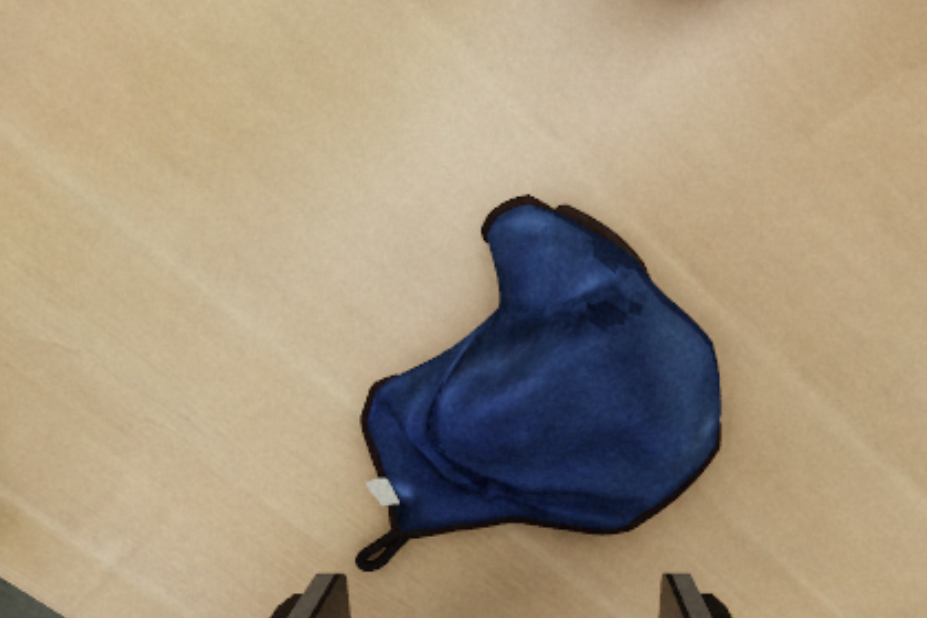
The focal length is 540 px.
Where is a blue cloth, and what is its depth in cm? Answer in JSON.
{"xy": [585, 385], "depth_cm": 23.3}
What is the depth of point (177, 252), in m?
0.298
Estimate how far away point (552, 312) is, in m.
0.247
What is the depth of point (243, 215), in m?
0.293
